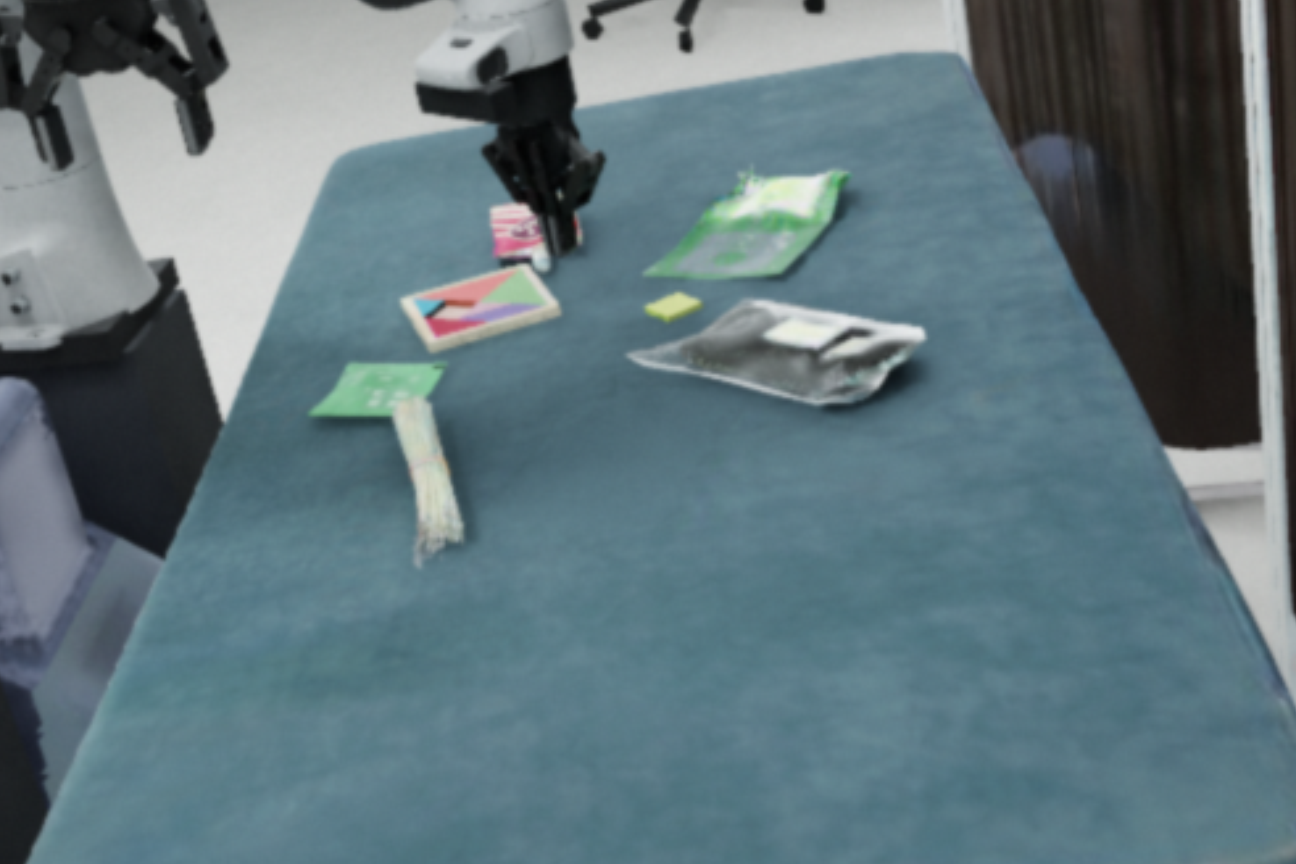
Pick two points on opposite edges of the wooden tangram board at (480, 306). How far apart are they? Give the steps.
True size ≈ 11.8 cm
Edge pixels: (414, 326), (545, 288)
Size in the image = √((545 − 414)² + (326 − 288)²) = 136 px
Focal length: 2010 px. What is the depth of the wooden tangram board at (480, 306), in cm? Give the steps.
Depth = focal length × true size / size in the image = 2010 × 11.8 / 136 = 174.4 cm
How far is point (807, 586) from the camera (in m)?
1.258
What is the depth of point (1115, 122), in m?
2.352
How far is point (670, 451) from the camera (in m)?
1.454
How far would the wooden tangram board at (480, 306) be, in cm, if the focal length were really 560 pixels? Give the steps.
Depth = focal length × true size / size in the image = 560 × 11.8 / 136 = 48.6 cm
